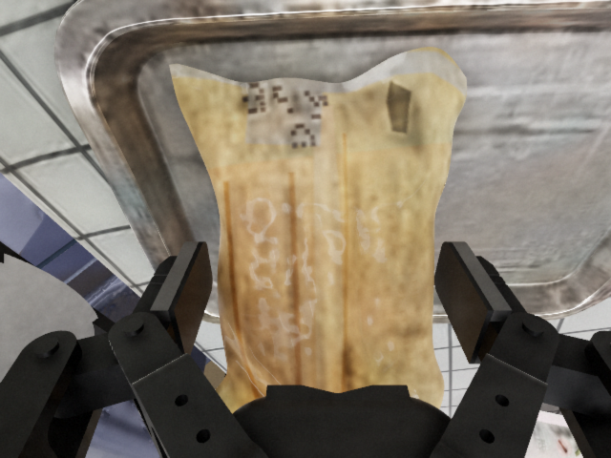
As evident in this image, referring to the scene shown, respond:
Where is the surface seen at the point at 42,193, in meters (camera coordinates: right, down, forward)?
(-0.127, -0.017, 0.177)

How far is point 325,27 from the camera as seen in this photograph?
0.375ft

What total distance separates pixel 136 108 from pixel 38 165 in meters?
0.07

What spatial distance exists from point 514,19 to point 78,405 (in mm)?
163

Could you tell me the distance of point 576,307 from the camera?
0.714 ft

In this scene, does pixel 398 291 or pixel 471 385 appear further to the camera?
pixel 398 291

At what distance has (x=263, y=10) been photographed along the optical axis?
104mm

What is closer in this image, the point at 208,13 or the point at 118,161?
the point at 208,13

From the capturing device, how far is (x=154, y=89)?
0.441ft

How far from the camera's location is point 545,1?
0.10m

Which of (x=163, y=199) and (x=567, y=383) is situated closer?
(x=567, y=383)

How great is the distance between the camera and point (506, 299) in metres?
0.11

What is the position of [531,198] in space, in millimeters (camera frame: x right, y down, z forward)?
(107, -14, 173)

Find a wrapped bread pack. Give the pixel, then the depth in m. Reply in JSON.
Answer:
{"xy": [295, 216], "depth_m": 0.117}

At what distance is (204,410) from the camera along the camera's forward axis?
0.226 ft

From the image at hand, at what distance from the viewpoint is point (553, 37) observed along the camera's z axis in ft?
0.40

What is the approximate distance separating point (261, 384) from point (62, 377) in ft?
0.22

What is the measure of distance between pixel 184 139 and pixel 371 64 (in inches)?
3.09
